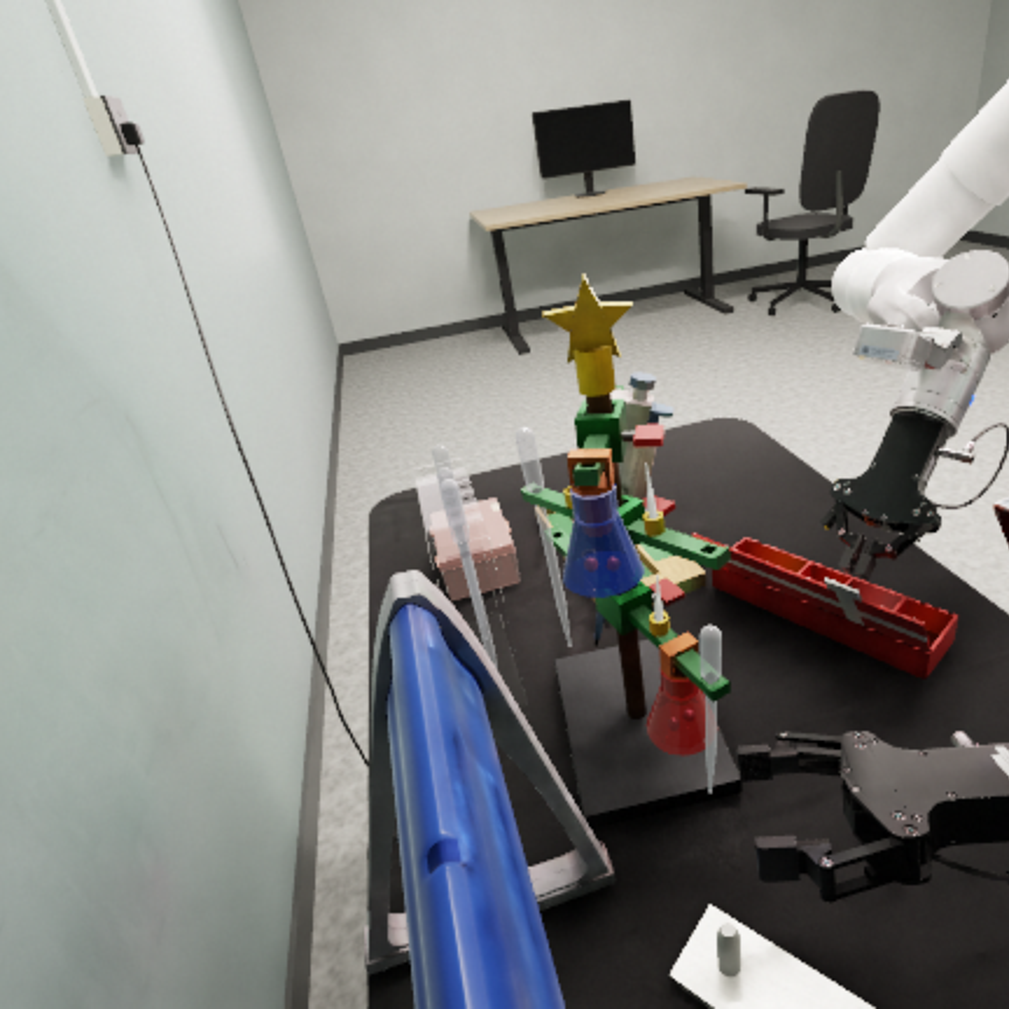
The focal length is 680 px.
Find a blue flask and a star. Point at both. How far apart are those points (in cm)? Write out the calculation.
Blue flask: at (610, 573), depth ≈ 40.2 cm
Star: at (592, 356), depth ≈ 40.3 cm
Difference in the image plane ≈ 12.9 cm
Depth difference = 40.3 - 40.2 = 0.1 cm
Distance = sqrt(difference in the image plane^2 + depth difference^2) = sqrt(12.9^2 + 0.1^2) = 12.9 cm
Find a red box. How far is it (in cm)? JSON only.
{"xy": [916, 634], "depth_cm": 54.8}
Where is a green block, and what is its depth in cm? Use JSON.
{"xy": [641, 601], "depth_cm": 49.3}
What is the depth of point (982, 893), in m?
0.431
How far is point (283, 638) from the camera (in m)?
1.511
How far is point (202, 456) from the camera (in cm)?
126.2
